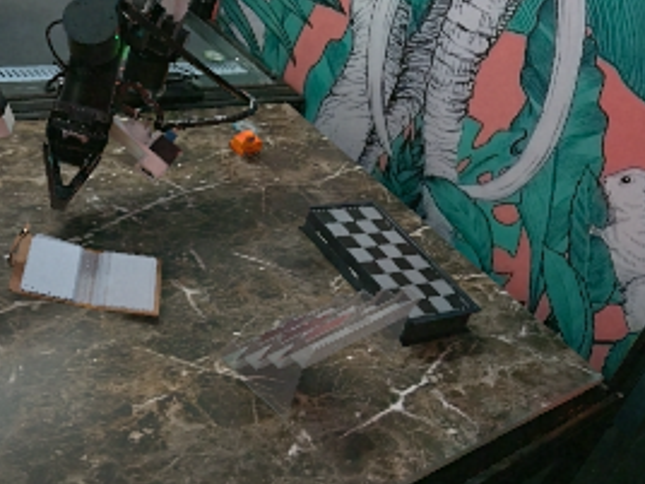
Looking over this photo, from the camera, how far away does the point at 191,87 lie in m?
1.565

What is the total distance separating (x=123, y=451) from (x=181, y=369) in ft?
0.445

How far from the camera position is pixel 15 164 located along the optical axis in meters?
1.257

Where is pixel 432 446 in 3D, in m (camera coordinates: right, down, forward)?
(0.121, 0.225, 1.093)

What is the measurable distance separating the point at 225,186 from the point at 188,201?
0.078 m

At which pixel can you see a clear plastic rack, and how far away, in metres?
[268, 364], 1.045 metres

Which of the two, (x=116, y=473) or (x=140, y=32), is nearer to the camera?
(x=116, y=473)

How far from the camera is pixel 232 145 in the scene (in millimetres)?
1471

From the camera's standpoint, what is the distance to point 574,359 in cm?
134.1

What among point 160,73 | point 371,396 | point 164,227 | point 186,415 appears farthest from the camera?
point 160,73

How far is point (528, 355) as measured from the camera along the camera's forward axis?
1.310m

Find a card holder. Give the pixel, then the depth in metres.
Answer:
(34, 263), 1.099 metres

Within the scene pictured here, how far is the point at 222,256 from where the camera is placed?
49.26 inches

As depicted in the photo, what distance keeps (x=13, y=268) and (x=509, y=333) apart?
638 millimetres

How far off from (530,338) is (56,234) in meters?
0.631

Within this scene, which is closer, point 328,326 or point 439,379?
point 328,326

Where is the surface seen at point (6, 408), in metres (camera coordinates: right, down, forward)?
(-0.286, 0.151, 0.938)

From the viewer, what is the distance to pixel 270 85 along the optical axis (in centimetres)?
171.7

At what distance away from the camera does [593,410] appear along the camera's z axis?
129.0 cm
